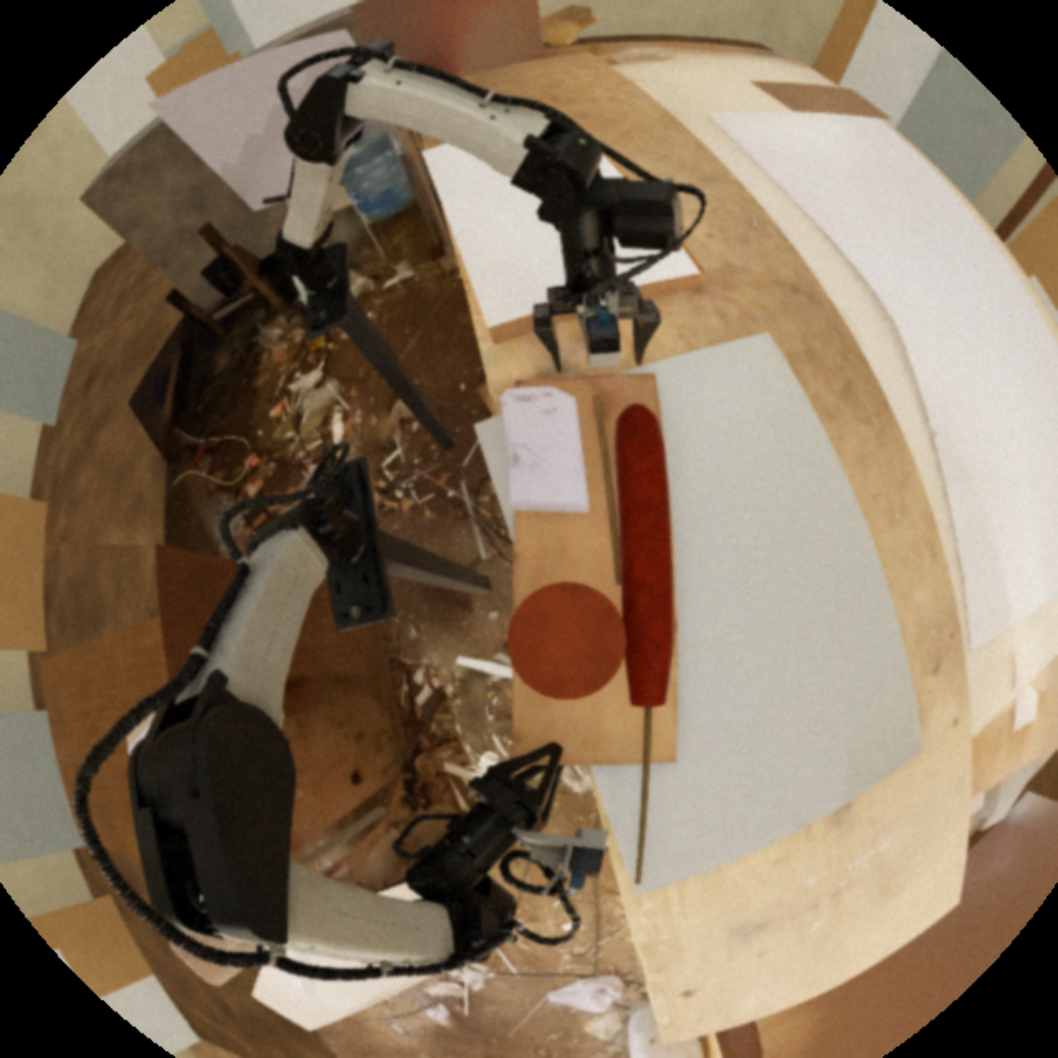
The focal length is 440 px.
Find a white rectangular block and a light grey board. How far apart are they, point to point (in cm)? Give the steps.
White rectangular block: pixel (538, 480), depth ≈ 45.6 cm
Light grey board: pixel (834, 714), depth ≈ 39.8 cm
Difference across the image ≈ 44.3 cm
Depth difference = 45.6 - 39.8 = 5.8 cm
Total distance = √(difference across the image² + depth difference²) = √(44.3² + 5.8²) = 44.7 cm
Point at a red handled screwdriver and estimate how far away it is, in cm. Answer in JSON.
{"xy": [642, 505], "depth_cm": 41.3}
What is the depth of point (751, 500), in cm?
46.2
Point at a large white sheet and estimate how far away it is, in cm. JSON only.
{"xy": [982, 377], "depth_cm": 53.2}
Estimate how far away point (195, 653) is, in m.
0.206
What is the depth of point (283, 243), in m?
0.465
